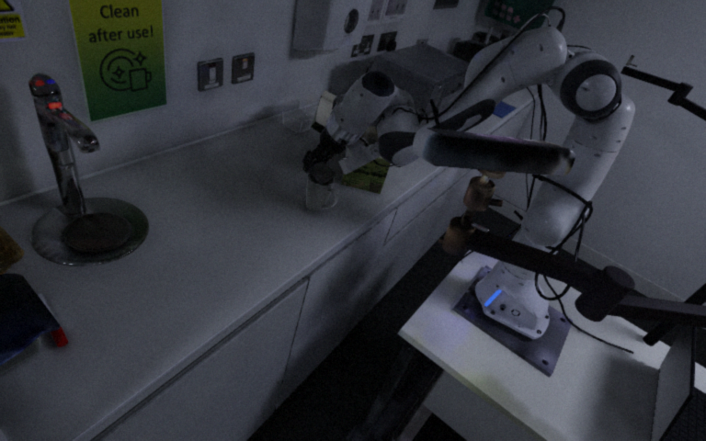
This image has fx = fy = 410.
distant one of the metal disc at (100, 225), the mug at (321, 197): The mug
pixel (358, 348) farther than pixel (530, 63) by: 43.5 inches
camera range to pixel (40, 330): 25.8 inches
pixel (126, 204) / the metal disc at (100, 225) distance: 3.8 inches
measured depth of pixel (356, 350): 75.0 inches
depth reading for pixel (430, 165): 60.2 inches
